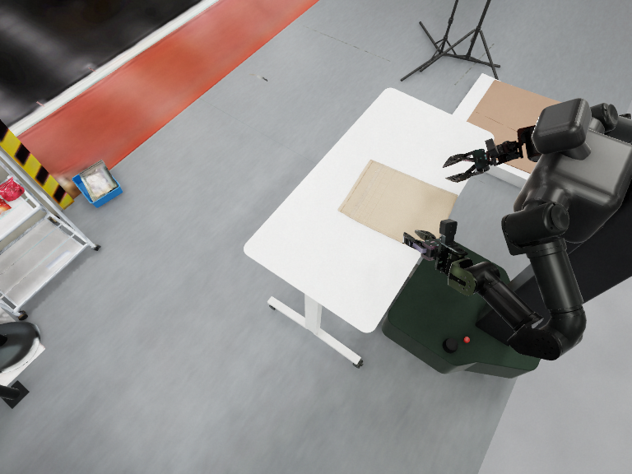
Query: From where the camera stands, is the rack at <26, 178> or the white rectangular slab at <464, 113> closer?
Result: the rack
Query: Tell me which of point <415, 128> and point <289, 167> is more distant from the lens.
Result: point <289, 167>
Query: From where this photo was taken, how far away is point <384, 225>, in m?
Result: approx. 1.60 meters
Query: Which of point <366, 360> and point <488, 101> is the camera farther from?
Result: point <488, 101>
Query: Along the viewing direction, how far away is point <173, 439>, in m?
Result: approx. 1.91 meters
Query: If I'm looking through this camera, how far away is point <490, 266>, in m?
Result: approx. 1.17 meters
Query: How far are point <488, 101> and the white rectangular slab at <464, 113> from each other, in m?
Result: approx. 0.24 meters
